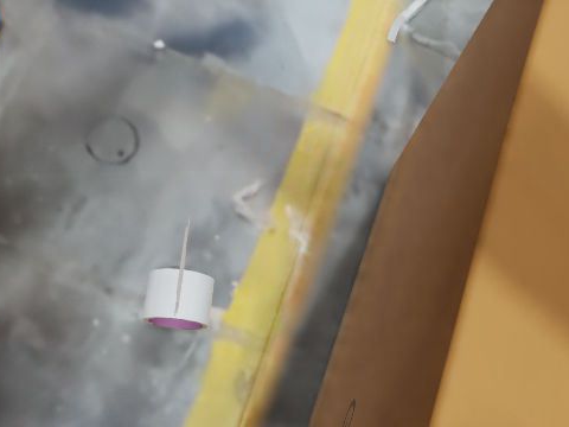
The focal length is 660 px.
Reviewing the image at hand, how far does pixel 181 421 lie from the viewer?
3.355 ft

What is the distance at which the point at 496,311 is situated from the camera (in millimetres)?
384

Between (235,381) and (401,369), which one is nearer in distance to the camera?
(401,369)

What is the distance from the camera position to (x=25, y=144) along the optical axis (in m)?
1.118

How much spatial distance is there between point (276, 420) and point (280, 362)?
0.091 meters

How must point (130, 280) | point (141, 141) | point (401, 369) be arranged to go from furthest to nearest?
1. point (141, 141)
2. point (130, 280)
3. point (401, 369)

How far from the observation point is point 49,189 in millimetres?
1101

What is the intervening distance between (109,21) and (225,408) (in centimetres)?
72.4

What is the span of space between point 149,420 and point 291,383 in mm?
229

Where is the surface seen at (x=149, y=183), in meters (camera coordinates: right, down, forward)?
(-0.232, -0.052, 1.134)

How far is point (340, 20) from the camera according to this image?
1.304 meters

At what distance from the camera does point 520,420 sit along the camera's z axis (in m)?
0.365

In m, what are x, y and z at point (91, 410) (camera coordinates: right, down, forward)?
(-0.294, 0.302, 1.006)

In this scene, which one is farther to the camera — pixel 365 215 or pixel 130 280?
pixel 365 215

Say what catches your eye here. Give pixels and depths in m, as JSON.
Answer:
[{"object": "tape", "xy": [173, 282], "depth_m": 0.985}]

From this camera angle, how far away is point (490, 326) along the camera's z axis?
38.0 cm

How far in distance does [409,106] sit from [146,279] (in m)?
0.596

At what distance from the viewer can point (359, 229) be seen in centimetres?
117.2
